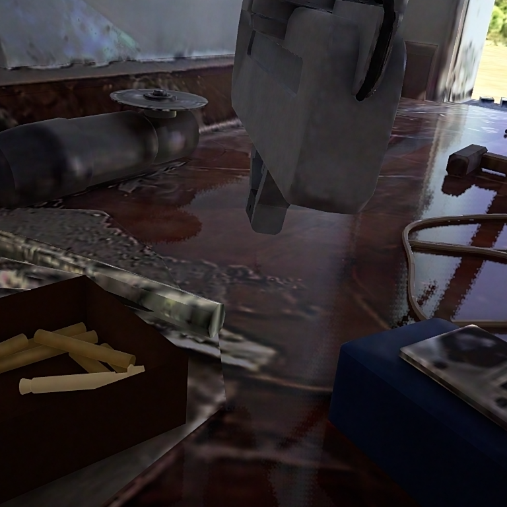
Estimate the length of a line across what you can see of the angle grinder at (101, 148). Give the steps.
Physical span: about 7.2 cm
Edges: (91, 115), (112, 179)
Span in pixels = sqrt((112 - 91)^2 + (179 - 115)^2) = 67 px
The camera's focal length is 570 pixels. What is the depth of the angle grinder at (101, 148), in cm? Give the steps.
Distance = focal length * physical span / span in pixels = 570 * 7.2 / 67 = 61.3 cm
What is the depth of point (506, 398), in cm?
25.1
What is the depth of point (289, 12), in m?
0.27
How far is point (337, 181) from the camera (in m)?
0.23
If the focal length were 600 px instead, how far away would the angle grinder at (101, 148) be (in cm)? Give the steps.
Distance = focal length * physical span / span in pixels = 600 * 7.2 / 67 = 64.5 cm
